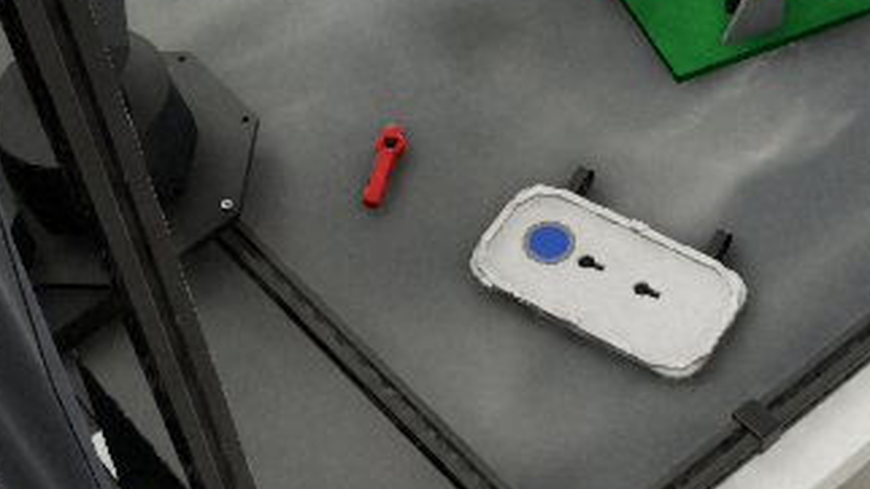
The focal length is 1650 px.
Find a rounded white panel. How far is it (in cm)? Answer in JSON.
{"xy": [698, 317], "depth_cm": 103.0}
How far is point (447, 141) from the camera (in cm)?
116.5
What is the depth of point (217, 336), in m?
1.097
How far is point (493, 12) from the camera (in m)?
1.235
